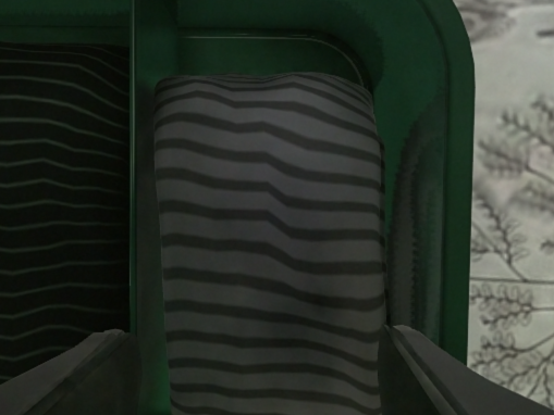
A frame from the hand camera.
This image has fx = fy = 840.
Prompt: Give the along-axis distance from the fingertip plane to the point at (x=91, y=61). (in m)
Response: 0.069

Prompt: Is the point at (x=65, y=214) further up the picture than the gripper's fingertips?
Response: yes

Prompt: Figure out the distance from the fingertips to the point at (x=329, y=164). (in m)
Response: 0.043

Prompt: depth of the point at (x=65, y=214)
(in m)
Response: 0.177

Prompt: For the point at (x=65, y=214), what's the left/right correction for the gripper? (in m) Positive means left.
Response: 0.042

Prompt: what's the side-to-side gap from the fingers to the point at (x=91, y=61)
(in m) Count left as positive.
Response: 0.039

